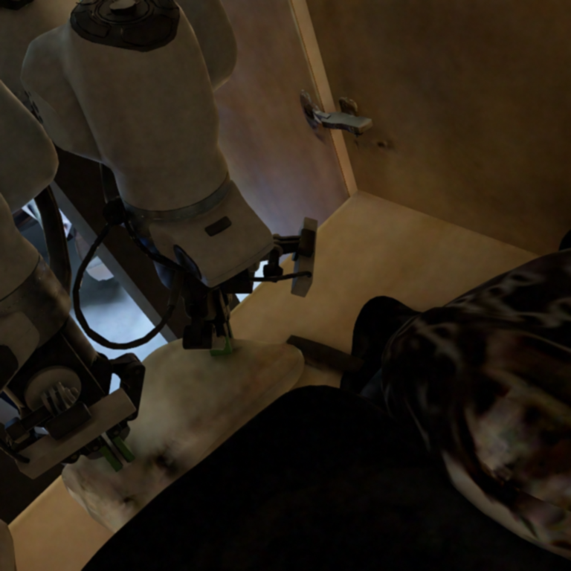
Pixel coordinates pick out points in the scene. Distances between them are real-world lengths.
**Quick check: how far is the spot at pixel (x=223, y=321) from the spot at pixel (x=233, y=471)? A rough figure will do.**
Roughly 0.17 m.

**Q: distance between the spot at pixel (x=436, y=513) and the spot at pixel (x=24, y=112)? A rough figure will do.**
Roughly 0.43 m.

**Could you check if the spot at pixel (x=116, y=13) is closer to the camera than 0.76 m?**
Yes.

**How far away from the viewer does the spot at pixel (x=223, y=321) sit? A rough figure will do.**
Roughly 0.54 m.

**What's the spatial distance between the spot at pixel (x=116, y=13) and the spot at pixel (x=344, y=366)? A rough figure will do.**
Roughly 0.39 m.

